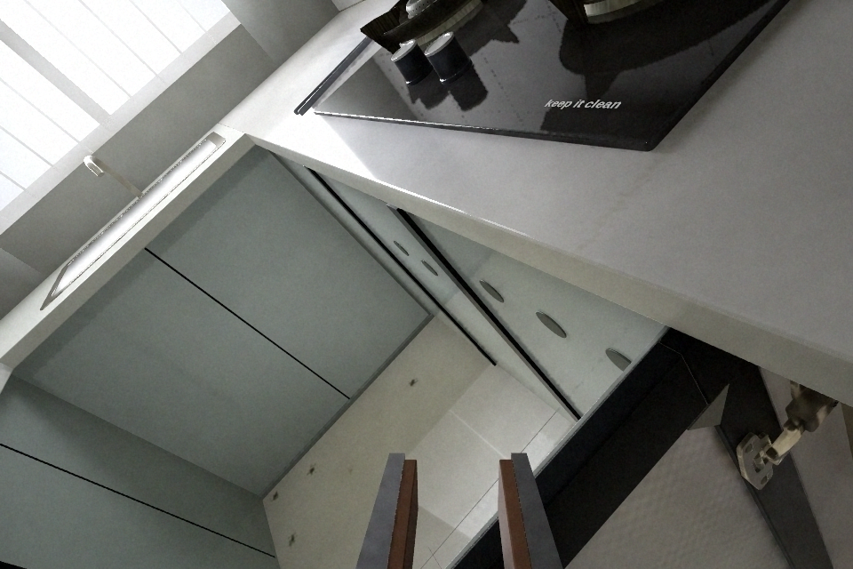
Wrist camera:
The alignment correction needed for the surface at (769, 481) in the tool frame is 21.4 centimetres right and 14.2 centimetres down.
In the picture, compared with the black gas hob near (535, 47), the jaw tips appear lower.
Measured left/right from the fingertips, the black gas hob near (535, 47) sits 7.4 centimetres right.
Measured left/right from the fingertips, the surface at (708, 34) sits 15.8 centimetres right.
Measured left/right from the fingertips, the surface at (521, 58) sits 6.1 centimetres right.
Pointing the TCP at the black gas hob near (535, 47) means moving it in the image up.
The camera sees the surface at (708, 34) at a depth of 30.9 centimetres.
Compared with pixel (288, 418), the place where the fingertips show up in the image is lower.
